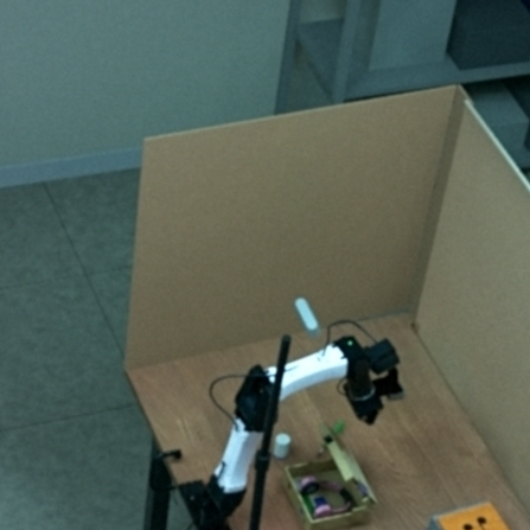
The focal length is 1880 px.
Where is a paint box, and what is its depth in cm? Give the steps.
Location: (336, 466)
Endpoints: (291, 501), (357, 466)
Apparent size = sqrt((357 - 291)**2 + (501 - 466)**2) = 75 px
Physical size ~ 18.1 cm
Depth = focal length * physical size / apparent size = 1880 * 18.1 / 75 = 453.7 cm
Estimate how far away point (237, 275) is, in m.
4.692
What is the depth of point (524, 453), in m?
4.566
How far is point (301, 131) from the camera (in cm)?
443.7
